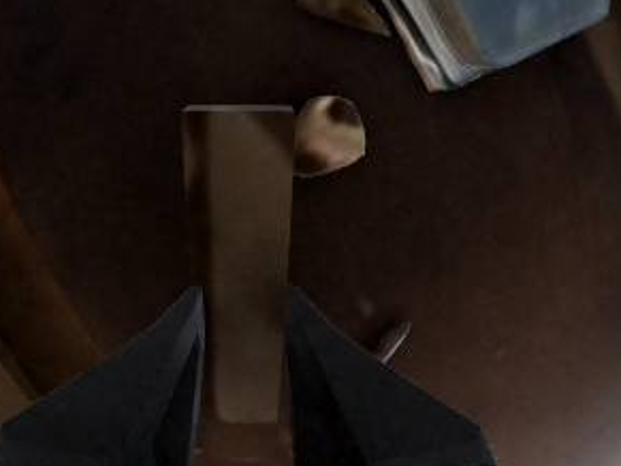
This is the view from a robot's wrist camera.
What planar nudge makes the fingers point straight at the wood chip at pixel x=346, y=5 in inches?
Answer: right 1.4, up 3.3
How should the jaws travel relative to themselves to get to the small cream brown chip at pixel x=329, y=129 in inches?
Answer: right 1.1, up 1.7, forward 1.3
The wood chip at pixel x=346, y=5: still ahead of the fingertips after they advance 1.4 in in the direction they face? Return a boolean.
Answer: True
